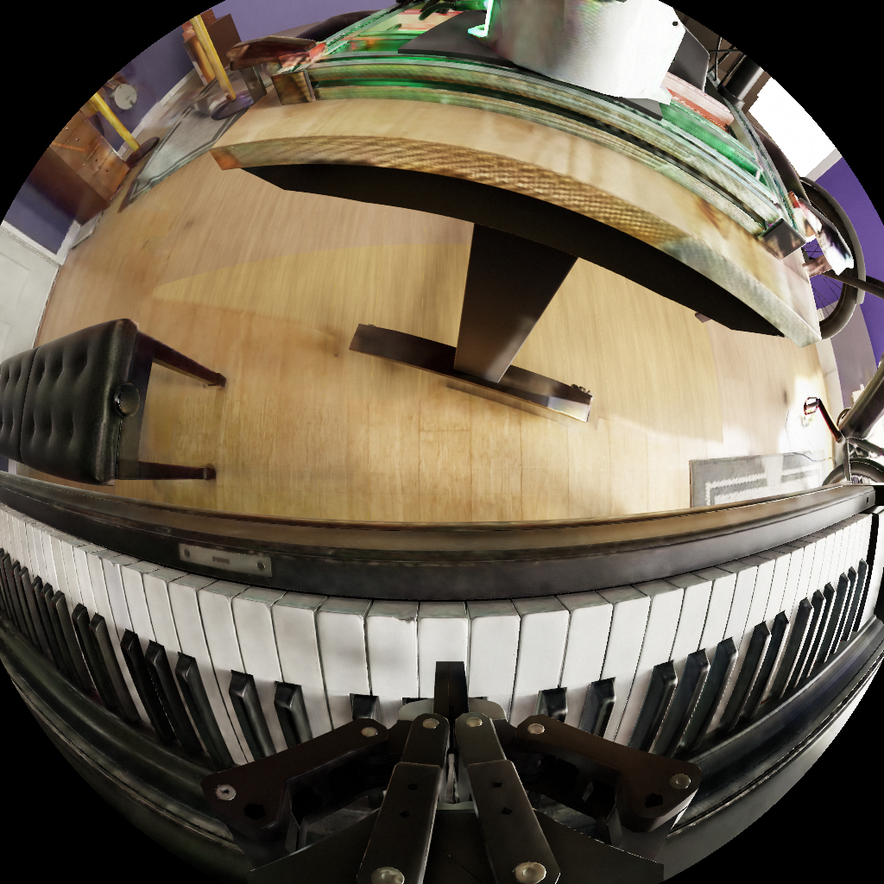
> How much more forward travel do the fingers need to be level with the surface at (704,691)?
1.7cm
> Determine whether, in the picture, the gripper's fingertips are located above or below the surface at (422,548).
below
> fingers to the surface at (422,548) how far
6.8cm
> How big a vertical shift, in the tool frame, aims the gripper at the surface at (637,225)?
26.8cm up
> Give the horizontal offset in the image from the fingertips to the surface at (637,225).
14.2cm right
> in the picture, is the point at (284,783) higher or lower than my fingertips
lower
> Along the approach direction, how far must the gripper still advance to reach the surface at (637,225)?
4.4cm
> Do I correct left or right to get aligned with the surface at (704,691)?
right
